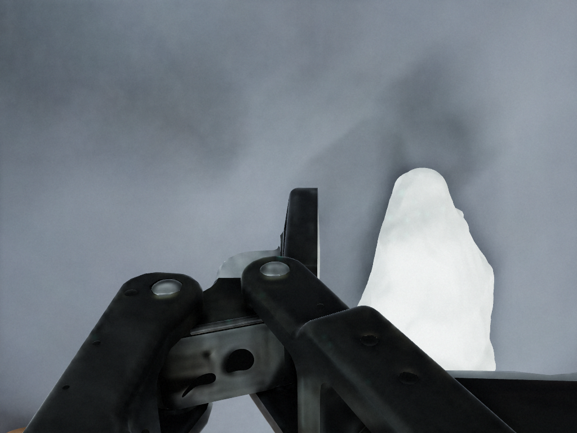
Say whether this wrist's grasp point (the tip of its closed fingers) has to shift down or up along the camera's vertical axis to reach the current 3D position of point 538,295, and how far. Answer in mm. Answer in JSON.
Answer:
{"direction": "down", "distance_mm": 25}

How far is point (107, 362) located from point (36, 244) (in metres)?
0.125

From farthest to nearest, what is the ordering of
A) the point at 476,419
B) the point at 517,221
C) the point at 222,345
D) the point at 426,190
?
the point at 517,221 → the point at 426,190 → the point at 222,345 → the point at 476,419

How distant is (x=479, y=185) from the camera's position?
195 millimetres

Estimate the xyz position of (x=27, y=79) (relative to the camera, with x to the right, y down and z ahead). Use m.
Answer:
(-0.072, -0.038, 0.187)

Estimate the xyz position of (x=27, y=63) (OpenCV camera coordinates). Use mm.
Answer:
(-71, -41, 186)

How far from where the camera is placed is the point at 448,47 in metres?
0.179

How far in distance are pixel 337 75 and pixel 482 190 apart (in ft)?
0.176

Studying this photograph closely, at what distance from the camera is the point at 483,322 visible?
0.188m

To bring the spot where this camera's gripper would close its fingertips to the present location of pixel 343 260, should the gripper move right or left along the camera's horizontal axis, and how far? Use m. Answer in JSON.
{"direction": "left", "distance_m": 0.024}

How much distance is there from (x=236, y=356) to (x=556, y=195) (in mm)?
120

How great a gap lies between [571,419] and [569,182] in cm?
12.0

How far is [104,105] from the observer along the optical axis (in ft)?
0.622

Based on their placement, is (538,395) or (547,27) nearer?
(538,395)

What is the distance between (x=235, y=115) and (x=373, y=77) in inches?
1.54

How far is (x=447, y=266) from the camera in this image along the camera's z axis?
17.1 cm

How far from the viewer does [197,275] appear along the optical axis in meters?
0.211

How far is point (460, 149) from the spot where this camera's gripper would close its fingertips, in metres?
0.029

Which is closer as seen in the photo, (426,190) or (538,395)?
(538,395)

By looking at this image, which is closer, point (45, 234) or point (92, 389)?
point (92, 389)

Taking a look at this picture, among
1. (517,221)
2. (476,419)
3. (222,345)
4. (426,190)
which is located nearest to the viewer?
(476,419)

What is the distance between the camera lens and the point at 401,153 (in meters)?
0.192

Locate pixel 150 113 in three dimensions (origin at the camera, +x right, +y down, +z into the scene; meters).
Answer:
(-0.039, -0.029, 0.190)

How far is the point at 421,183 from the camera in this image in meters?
0.171

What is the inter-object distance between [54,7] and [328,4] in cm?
7.2

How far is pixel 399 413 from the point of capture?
79mm

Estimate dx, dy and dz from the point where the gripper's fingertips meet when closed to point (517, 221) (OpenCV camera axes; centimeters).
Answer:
(2.6, 0.2, 3.1)
